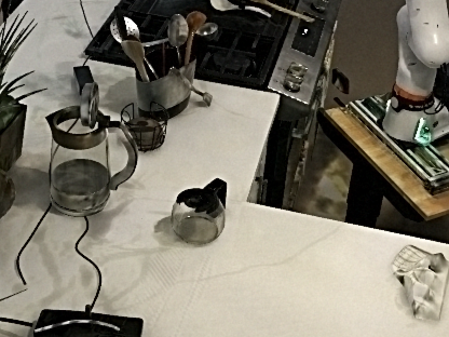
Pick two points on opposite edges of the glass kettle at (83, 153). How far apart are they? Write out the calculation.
Actual size: about 24.5 cm
Endpoints: (55, 111), (109, 192)
Apparent size = sqrt((109 - 55)^2 + (192 - 111)^2) = 97 px
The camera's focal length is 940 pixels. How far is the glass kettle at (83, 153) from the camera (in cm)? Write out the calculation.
Depth = focal length * actual size / apparent size = 940 * 24.5 / 97 = 237.4 cm
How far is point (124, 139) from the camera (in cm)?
219.1
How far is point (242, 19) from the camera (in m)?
3.05
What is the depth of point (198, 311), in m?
2.02
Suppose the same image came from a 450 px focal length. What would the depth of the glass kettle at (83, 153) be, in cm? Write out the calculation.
Depth = focal length * actual size / apparent size = 450 * 24.5 / 97 = 113.7 cm
